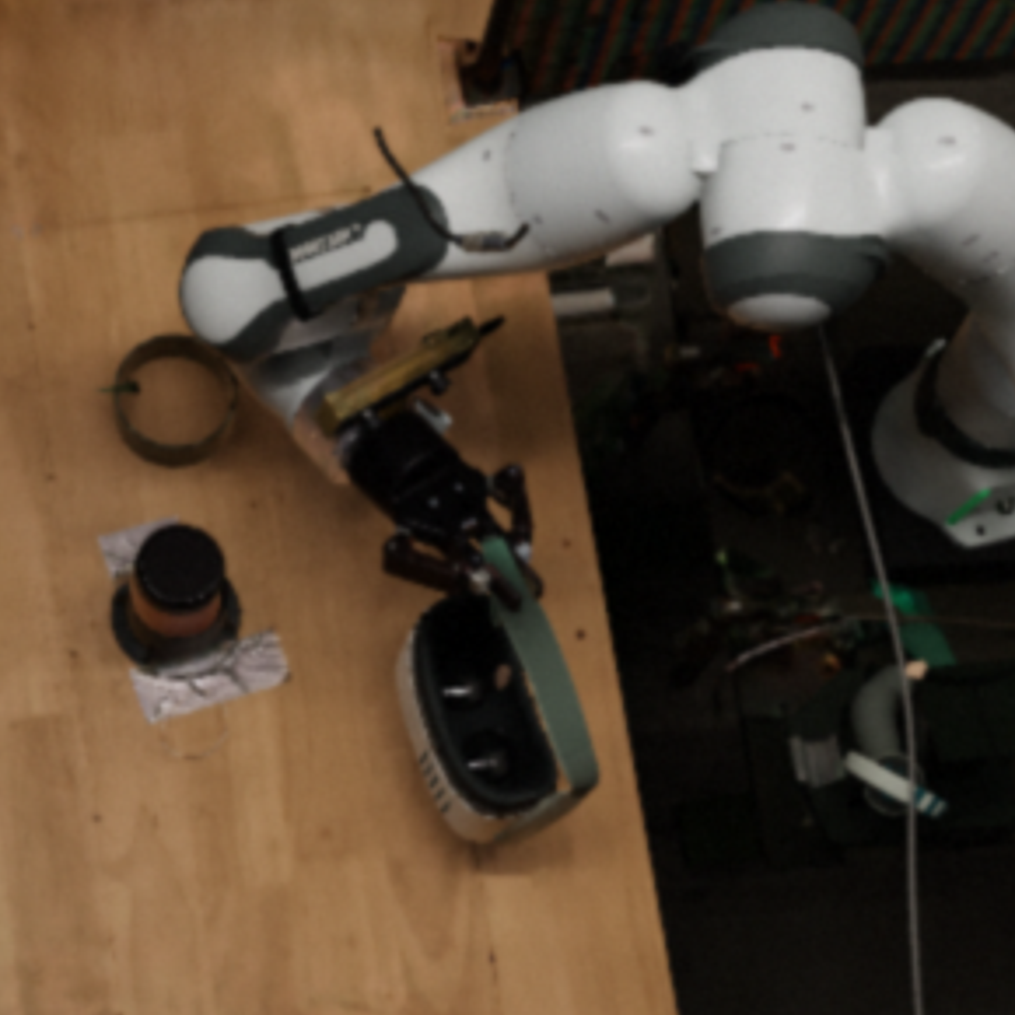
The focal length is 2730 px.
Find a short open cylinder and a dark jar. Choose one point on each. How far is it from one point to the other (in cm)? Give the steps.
Short open cylinder: pixel (180, 453), depth ≈ 224.8 cm
Dark jar: pixel (176, 572), depth ≈ 211.9 cm
Difference in the image plane ≈ 10.8 cm
Depth difference = 224.8 - 211.9 = 12.9 cm
Straight-line distance = √(difference in the image plane² + depth difference²) = √(10.8² + 12.9²) = 16.8 cm
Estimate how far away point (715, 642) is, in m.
2.362
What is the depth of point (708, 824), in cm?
295.6
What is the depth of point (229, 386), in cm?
228.3
